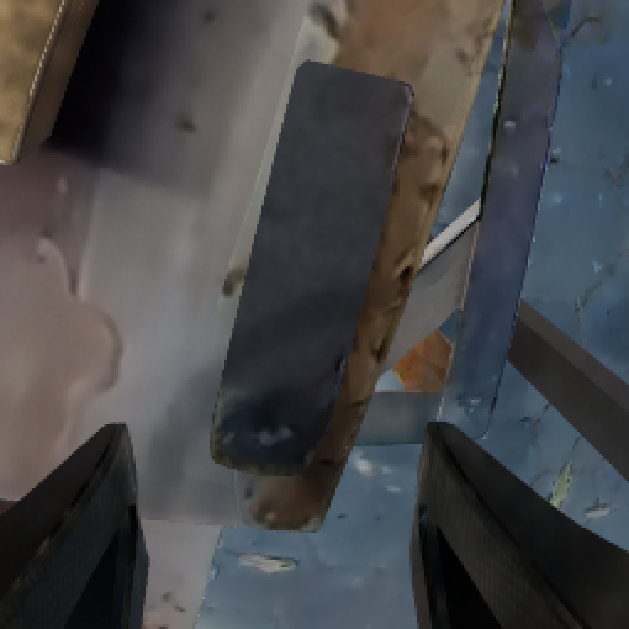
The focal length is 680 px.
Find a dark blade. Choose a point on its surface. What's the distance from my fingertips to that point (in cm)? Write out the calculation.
Where the fingertips would meet: pixel (273, 463), depth ≈ 9.5 cm
Dark blade: pixel (250, 435), depth ≈ 13.6 cm
Ahead = object depth - fingertip depth = 13.6 - 9.5 = 4.1 cm
Right of the fingertips ≈ -0.7 cm
Down from the fingertips ≈ 0.9 cm
Distance = sqrt(ahead^2 + right^2 + down^2) = sqrt(4.1^2 + (-0.7)^2 + 0.9^2) = 4.3 cm
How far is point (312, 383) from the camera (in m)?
0.135
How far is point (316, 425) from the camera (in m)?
0.138
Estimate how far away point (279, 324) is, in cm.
13.0
